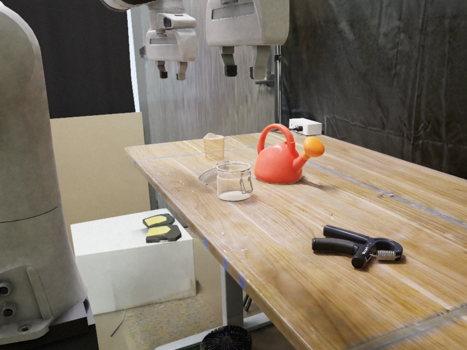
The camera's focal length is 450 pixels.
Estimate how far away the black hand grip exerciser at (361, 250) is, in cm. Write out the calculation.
True size ≈ 15.2 cm
Edges: (312, 239), (400, 260)
Apparent size = √((400 − 312)² + (260 − 239)²) = 90 px
Depth = focal length × true size ÷ apparent size = 450 × 15.2 ÷ 90 = 76.0 cm
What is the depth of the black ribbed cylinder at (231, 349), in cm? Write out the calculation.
True size ≈ 20.1 cm
Edges: (200, 349), (251, 349)
Apparent size = 251 − 200 = 51 px
Depth = focal length × true size ÷ apparent size = 450 × 20.1 ÷ 51 = 177.4 cm
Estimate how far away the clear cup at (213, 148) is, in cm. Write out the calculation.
True size ≈ 8.8 cm
Edges: (213, 133), (213, 162)
Apparent size = 162 − 133 = 29 px
Depth = focal length × true size ÷ apparent size = 450 × 8.8 ÷ 29 = 136.6 cm
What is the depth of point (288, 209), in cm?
100.4
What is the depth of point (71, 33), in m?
2.45
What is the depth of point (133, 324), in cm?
206.4
